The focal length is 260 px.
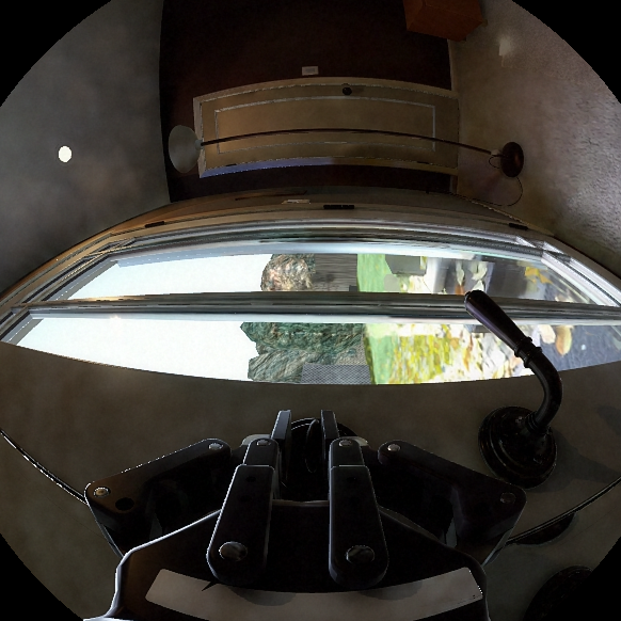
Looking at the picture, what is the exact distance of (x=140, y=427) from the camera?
0.489ft

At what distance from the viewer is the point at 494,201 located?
1234 millimetres

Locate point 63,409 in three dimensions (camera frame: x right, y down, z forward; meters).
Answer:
(-0.230, 0.088, 0.150)

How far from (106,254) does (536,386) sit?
1.036m

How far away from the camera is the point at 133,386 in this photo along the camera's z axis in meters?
0.184

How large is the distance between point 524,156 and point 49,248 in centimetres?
250.0

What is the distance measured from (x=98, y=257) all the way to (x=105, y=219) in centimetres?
97.2

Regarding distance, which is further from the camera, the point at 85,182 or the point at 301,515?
the point at 85,182

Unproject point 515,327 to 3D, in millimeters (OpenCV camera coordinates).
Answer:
(134, 9, 132)

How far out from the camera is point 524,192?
93.5 centimetres

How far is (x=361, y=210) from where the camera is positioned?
0.848 m

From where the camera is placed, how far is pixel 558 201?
0.701 metres

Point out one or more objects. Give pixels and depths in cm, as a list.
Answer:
- floor lamp (513, 156): 91.5 cm

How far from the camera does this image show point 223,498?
80mm

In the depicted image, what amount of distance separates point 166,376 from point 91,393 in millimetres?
85

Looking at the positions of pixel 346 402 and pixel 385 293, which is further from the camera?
pixel 385 293

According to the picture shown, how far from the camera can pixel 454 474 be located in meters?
0.062

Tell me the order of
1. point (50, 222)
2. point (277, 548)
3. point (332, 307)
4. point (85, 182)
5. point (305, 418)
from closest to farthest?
point (277, 548) → point (305, 418) → point (332, 307) → point (50, 222) → point (85, 182)
